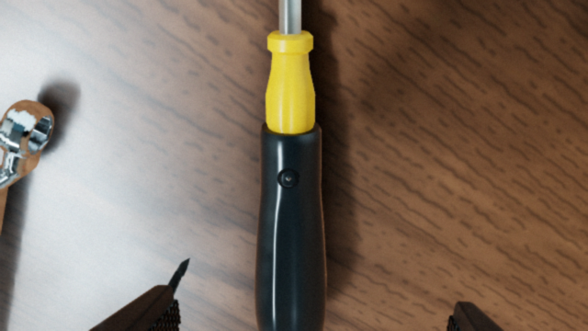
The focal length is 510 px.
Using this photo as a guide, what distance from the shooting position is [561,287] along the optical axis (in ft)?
0.544

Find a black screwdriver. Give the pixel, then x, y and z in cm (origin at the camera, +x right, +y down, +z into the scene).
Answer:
(302, 256), at (0.2, 2.6, 14.3)

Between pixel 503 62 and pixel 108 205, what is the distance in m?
0.126

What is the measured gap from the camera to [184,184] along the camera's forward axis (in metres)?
0.158

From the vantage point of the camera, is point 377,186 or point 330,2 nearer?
point 330,2

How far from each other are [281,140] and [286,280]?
43mm

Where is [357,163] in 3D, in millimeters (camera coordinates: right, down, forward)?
(19, -1, 151)

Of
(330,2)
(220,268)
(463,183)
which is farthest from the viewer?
(220,268)

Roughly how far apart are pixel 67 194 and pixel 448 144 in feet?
0.394

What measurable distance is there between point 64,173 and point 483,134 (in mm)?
128

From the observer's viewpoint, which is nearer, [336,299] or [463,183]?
[463,183]

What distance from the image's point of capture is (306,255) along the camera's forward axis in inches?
5.63

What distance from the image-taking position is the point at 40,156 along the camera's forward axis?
15.7cm

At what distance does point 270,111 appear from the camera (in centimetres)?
13.2

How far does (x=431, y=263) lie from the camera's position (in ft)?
0.542

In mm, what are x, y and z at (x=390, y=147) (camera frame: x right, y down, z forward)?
(28, -5, 148)

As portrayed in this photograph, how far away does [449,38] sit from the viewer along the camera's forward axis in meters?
0.133

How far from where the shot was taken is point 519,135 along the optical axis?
0.471ft
